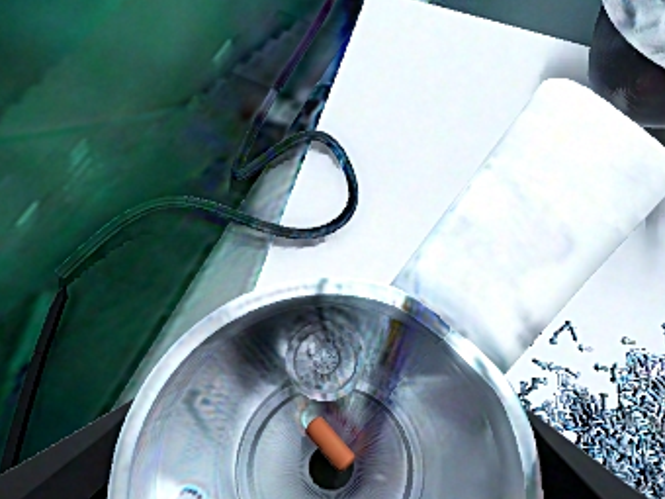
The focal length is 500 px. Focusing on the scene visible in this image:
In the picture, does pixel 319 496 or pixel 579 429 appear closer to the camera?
pixel 319 496

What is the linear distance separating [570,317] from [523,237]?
0.165m

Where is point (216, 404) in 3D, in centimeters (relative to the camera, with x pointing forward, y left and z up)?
(10.8, 2.5, -3.4)

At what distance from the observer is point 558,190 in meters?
0.105

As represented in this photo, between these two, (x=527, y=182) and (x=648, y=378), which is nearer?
(x=527, y=182)

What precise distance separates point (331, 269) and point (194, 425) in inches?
5.89

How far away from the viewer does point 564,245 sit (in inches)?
4.09

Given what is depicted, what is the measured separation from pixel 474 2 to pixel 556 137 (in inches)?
11.11

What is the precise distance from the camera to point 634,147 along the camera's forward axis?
10.4cm

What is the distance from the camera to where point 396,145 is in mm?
285

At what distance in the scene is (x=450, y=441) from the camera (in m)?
0.107

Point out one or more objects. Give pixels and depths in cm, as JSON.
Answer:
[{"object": "black cord", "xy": [16, 447], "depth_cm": 20.2}]

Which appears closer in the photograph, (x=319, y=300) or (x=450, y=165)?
(x=319, y=300)

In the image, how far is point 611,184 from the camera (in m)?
0.104

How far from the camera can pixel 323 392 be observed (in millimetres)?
106

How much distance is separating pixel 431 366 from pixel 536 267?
0.103 feet

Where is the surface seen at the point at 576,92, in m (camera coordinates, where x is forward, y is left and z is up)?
(0.107, -0.053, 0.034)

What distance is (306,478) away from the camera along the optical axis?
10.7 cm
